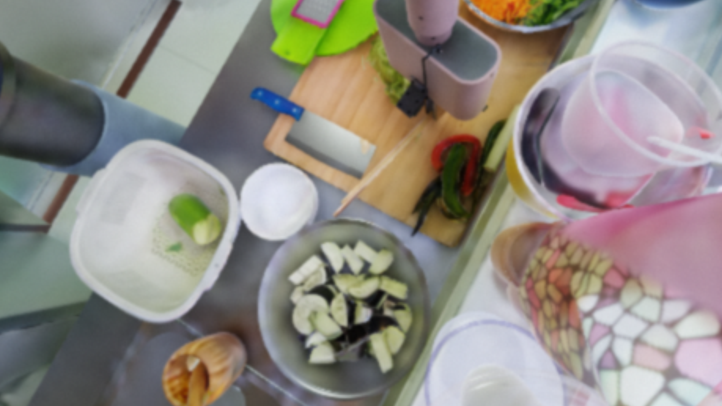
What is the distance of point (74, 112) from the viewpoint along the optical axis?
1.889 feet

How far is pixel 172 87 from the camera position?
1552 millimetres

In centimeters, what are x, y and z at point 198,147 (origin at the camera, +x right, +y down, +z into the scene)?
(-31.2, -11.1, 65.8)

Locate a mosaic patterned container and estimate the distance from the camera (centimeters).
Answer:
[663, 291], 17.0 centimeters

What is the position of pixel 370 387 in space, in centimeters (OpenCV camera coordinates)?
(1.6, 26.9, 49.6)

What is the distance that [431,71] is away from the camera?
338mm

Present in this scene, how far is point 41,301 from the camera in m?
1.16

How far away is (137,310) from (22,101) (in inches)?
13.72

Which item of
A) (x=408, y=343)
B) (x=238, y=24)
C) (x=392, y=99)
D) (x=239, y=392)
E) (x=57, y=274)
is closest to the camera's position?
(x=408, y=343)

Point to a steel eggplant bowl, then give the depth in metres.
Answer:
(277, 282), 0.554 metres

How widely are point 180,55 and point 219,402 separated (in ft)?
4.83

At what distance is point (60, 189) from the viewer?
159.4 cm

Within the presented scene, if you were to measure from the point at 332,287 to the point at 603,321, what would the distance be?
42.3 centimetres

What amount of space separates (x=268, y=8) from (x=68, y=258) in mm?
1405

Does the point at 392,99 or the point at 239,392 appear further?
the point at 239,392

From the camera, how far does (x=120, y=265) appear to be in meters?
0.60

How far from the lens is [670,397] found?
0.472 feet

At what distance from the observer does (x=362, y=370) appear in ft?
1.75

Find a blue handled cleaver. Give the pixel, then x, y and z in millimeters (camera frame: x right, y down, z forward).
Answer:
(313, 140), at (-81, -112, 590)

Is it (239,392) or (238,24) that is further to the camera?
(238,24)
